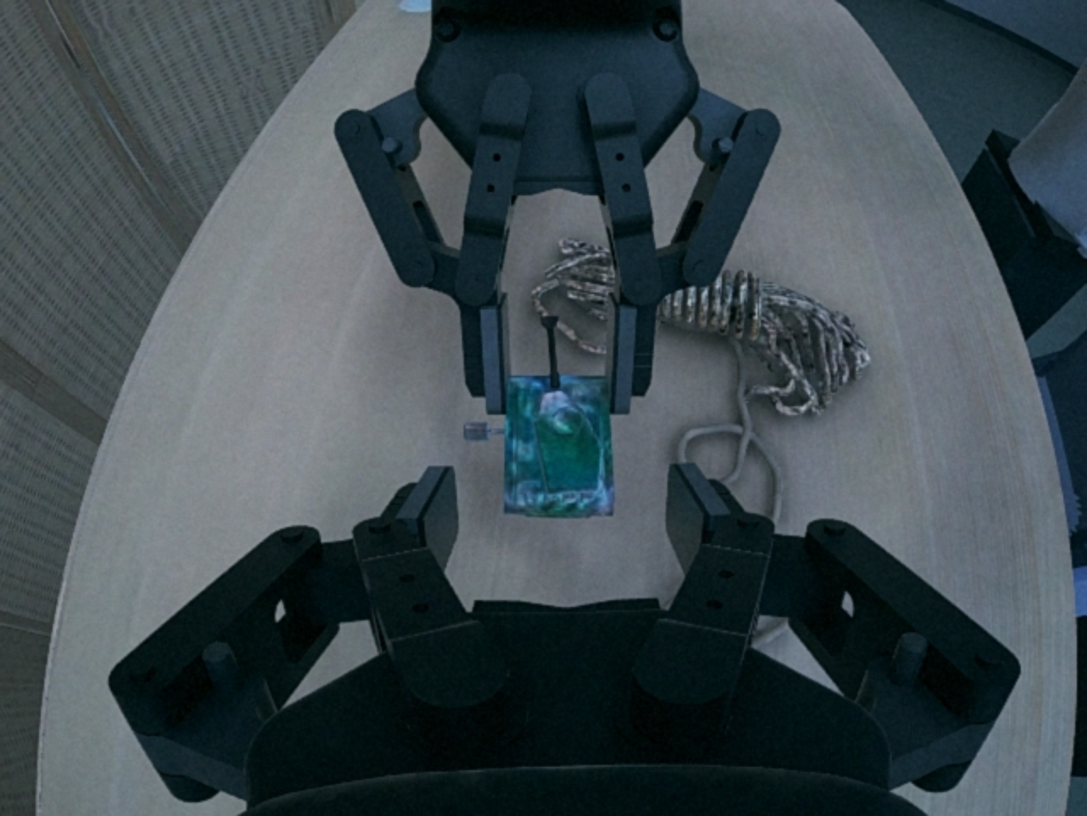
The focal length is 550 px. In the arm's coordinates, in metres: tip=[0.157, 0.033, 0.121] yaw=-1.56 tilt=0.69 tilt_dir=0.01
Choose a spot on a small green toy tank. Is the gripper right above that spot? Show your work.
Small green toy tank: pixel (569, 424)
Going straight down, the gripper lands at: (561, 517)
Error right in the picture ≈ 0.002 m
Error up in the picture ≈ 0.024 m
Picture right, in the arm's axes = (cos(yaw), sin(yaw)) = (cos(-1.56), sin(-1.56)) = (0.011, -1.000)
Picture up, in the arm's axes = (-sin(yaw), cos(yaw)) = (1.000, 0.011)
Move = error right · picture right + error up · picture up = 0.002 · (0.011, -1.000) + 0.024 · (1.000, 0.011) = (0.024, -0.002) m
Goal = tip + move = (0.157, 0.033) + (0.024, -0.002) = (0.181, 0.031) m
Length of the move = √(0.024² + (-0.002)²) = 0.024 m
Lined up (within 0.02 m)? 0.024 ≥ 0.02, so no
